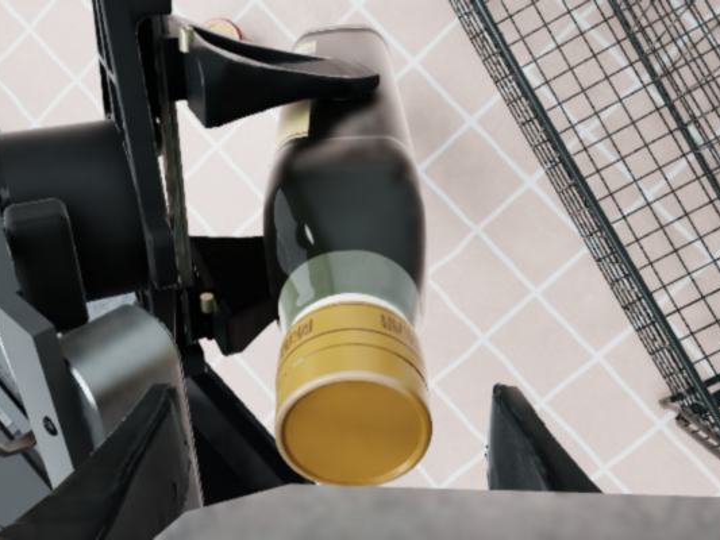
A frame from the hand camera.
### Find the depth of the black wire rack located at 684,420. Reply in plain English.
It's about 330 mm away.

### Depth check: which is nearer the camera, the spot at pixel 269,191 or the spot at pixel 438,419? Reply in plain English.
Closer: the spot at pixel 269,191

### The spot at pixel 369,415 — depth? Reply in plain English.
Somewhere near 142 mm.

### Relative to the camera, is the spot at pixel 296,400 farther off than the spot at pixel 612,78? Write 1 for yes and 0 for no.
0

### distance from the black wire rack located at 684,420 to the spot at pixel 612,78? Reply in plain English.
Best guess: 178 mm.

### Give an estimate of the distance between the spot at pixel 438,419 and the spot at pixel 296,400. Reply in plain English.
265 mm

